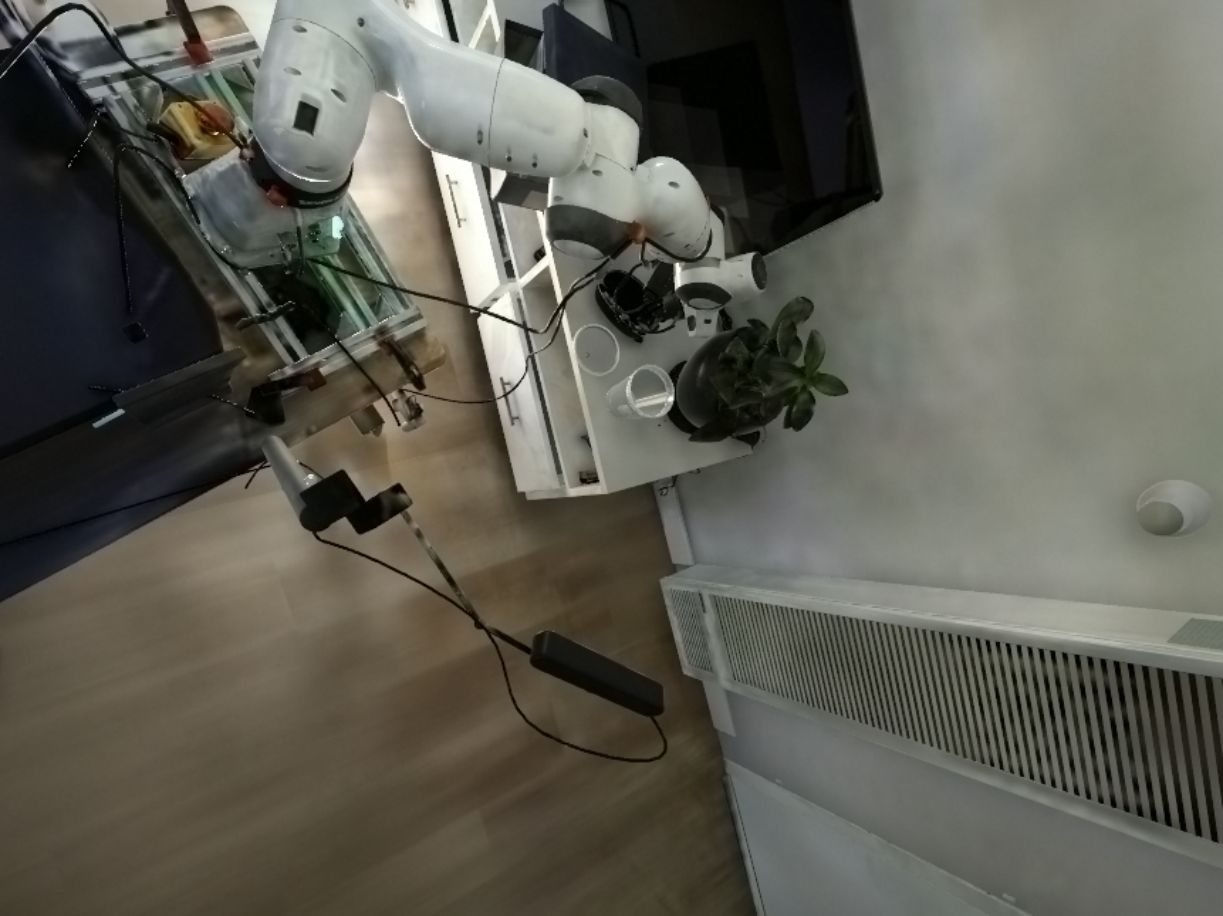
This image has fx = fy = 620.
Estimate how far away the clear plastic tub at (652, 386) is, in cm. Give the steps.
Physical span ~ 15.6 cm
Opposite edges: (608, 391), (674, 391)
Span in pixels = 674 - 608 = 66 px
Depth = focal length * physical span / span in pixels = 620 * 15.6 / 66 = 146.5 cm
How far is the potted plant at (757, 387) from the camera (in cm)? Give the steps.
Physical span ~ 21.9 cm
Opposite edges: (731, 330), (773, 420)
Span in pixels = sqrt((773 - 731)**2 + (420 - 330)**2) = 99 px
Depth = focal length * physical span / span in pixels = 620 * 21.9 / 99 = 137.2 cm
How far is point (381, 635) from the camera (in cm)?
176.5
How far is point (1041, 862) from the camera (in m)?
1.368
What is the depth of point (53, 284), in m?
0.821
